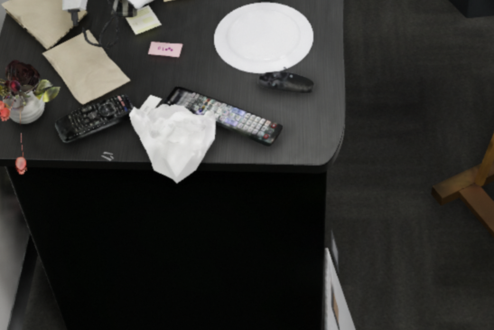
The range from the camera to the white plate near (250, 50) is 6.1 ft.
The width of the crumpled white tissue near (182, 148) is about 0.4 ft.
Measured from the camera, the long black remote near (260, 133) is 5.7 ft away.
